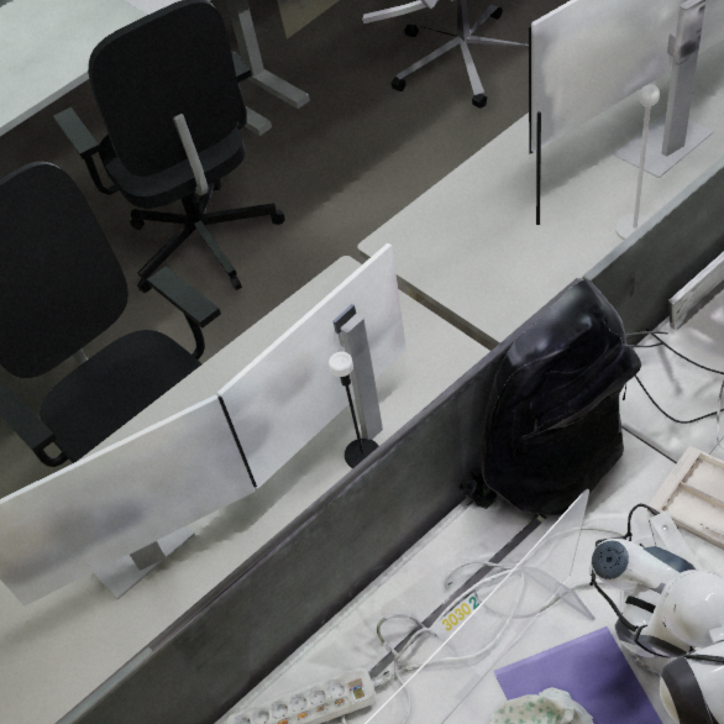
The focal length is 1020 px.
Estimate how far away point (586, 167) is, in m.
2.91
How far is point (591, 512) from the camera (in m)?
2.30
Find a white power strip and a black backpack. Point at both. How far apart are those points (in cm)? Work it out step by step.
White power strip: at (262, 715), depth ≈ 214.0 cm
Black backpack: at (562, 414), depth ≈ 203.2 cm
Gap in the image plane ≈ 86.7 cm
Depth gap = 214.0 − 203.2 = 10.8 cm
Straight-line distance = √(gap in the image plane² + depth gap²) = √(86.7² + 10.8²) = 87.4 cm
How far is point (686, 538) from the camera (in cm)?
222.5
